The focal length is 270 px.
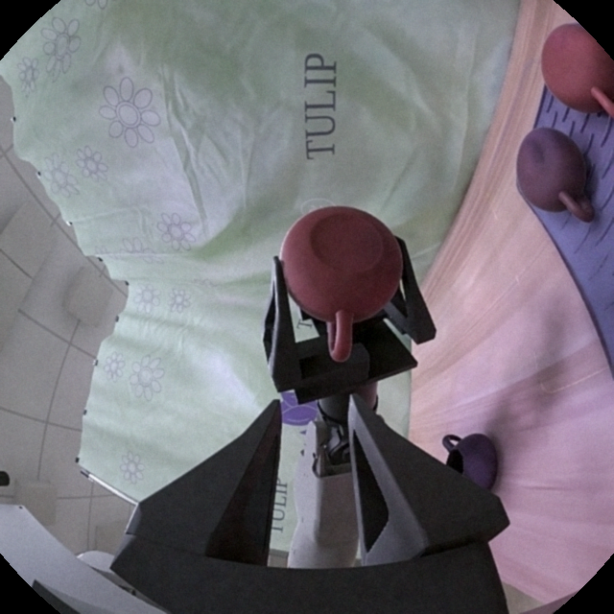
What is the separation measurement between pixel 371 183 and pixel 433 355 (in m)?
0.391

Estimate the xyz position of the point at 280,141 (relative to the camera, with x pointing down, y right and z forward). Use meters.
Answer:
(-0.263, -0.042, 0.375)

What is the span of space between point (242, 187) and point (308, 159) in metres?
0.134

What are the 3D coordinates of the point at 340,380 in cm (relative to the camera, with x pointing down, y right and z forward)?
(5.4, 2.4, 19.3)

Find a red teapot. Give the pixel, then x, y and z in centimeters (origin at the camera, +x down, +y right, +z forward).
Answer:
[330, 242], at (-3.8, 1.4, 15.7)

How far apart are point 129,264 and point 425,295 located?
0.937 meters

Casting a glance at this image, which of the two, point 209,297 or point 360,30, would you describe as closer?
point 360,30

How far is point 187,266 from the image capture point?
75.2 cm

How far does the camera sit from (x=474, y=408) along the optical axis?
1.101ft

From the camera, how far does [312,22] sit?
0.762 ft

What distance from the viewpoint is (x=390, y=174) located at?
0.420m

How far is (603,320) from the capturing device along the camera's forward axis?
120 millimetres

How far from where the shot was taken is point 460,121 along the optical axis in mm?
309

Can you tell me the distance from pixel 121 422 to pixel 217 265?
61.6cm

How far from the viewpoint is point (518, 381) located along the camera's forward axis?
0.241m

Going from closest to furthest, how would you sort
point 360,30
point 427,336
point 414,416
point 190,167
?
1. point 427,336
2. point 360,30
3. point 190,167
4. point 414,416

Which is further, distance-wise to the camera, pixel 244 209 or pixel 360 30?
pixel 244 209

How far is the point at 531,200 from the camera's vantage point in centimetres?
17.4

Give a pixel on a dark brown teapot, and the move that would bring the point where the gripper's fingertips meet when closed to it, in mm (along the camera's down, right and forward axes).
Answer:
(553,182), offset (-143, 194, 27)
